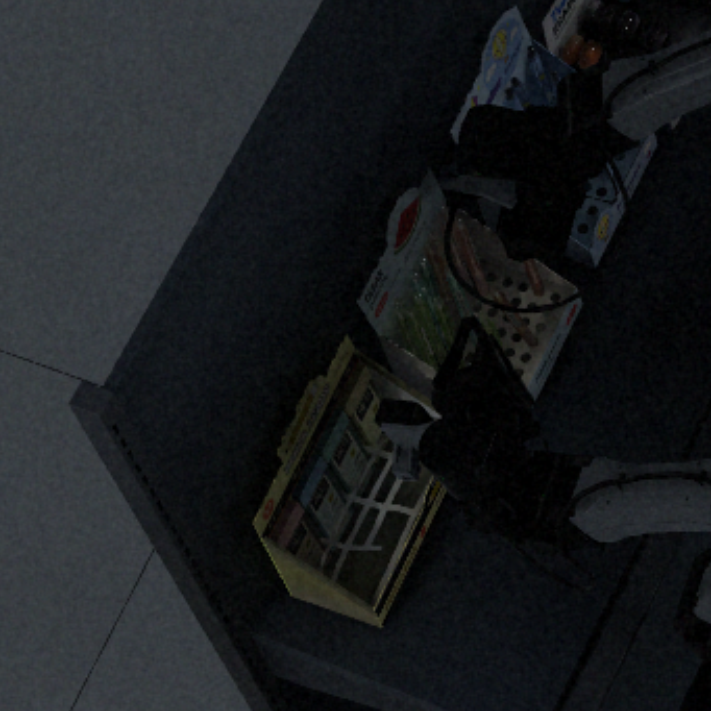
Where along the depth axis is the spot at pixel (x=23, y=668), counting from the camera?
507 cm
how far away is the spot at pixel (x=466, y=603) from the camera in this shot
365 cm
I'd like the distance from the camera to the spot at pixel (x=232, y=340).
344 cm
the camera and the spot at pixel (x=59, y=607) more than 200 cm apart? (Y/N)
Y
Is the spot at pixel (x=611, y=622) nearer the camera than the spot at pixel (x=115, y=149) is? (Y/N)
Y
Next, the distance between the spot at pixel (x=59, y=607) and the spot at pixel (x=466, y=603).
154 cm
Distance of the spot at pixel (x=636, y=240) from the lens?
380 cm
